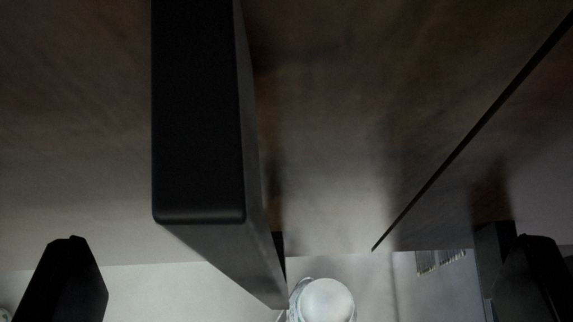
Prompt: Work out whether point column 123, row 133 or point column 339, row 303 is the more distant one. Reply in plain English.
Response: Of point column 123, row 133 and point column 339, row 303, the more distant from the viewpoint is point column 339, row 303.

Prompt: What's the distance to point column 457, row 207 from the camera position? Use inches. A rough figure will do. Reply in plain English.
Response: The picture puts point column 457, row 207 at a depth of 8 in.

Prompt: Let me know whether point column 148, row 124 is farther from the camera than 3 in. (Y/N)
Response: Y.

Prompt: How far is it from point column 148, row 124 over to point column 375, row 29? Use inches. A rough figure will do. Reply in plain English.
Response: The estimated distance from point column 375, row 29 to point column 148, row 124 is 2 in.

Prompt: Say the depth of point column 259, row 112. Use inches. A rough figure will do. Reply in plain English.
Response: The distance between the lens and point column 259, row 112 is 4 in.

